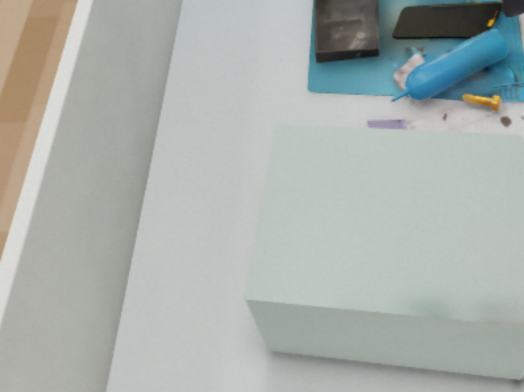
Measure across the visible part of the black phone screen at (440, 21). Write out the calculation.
True size ≈ 13.1 cm
Opposite edges: (396, 24), (497, 19)
Size in pixels = √((497 − 396)² + (24 − 19)²) = 101 px
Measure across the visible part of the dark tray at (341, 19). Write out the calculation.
True size ≈ 8.6 cm
Opposite edges: (314, 23), (379, 21)
Size in pixels = √((379 − 314)² + (23 − 21)²) = 65 px
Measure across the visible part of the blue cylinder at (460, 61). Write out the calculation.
True size ≈ 16.0 cm
Opposite edges: (392, 99), (503, 38)
Size in pixels = √((503 − 392)² + (99 − 38)²) = 127 px
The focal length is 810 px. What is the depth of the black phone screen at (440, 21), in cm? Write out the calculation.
Depth = focal length × true size ÷ size in pixels = 810 × 13.1 ÷ 101 = 105.1 cm
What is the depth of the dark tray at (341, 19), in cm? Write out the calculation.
Depth = focal length × true size ÷ size in pixels = 810 × 8.6 ÷ 65 = 107.2 cm
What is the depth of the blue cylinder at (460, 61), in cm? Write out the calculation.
Depth = focal length × true size ÷ size in pixels = 810 × 16.0 ÷ 127 = 102.0 cm
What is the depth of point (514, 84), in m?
0.99
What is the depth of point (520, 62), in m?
1.02
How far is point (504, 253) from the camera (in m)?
0.72
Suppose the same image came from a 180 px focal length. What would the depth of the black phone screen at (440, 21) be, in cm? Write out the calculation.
Depth = focal length × true size ÷ size in pixels = 180 × 13.1 ÷ 101 = 23.3 cm
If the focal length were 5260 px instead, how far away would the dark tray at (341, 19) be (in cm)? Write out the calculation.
Depth = focal length × true size ÷ size in pixels = 5260 × 8.6 ÷ 65 = 695.9 cm
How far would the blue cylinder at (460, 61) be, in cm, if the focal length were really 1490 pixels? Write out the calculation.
Depth = focal length × true size ÷ size in pixels = 1490 × 16.0 ÷ 127 = 187.7 cm
